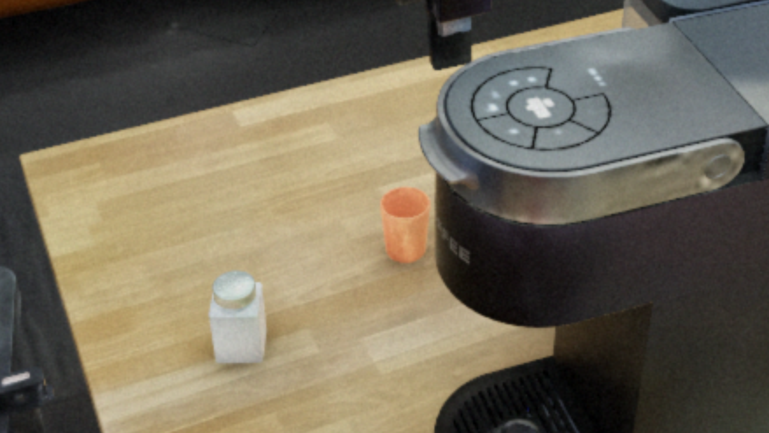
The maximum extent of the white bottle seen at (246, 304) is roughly 0.072 m.
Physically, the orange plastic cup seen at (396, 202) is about 0.061 m in length.
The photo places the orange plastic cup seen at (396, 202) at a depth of 1.028 m.
